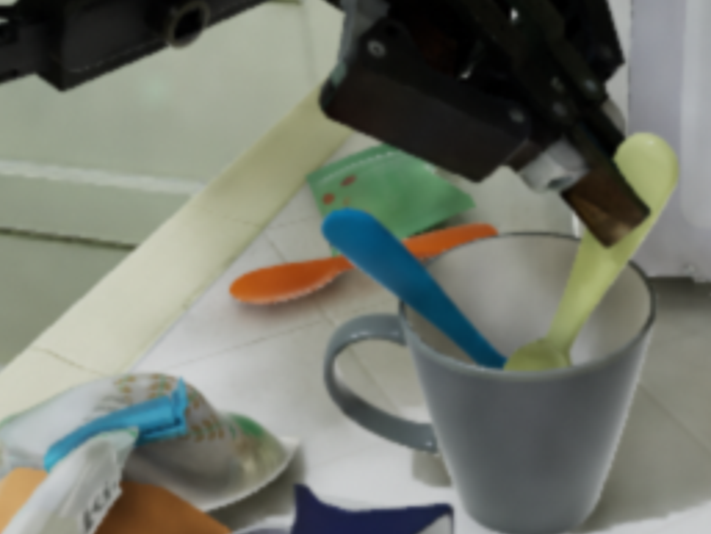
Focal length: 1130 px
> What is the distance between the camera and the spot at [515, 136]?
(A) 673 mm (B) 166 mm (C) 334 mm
C
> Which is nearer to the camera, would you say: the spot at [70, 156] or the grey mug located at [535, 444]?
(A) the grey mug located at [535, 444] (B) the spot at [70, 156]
A
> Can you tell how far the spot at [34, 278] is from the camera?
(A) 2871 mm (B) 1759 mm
B
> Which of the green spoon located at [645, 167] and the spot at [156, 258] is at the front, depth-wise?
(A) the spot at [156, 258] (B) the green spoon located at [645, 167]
B
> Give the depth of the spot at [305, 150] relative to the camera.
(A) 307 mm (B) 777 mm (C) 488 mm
B
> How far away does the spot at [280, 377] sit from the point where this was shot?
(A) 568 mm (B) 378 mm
A
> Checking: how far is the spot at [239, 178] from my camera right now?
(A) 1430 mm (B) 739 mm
B
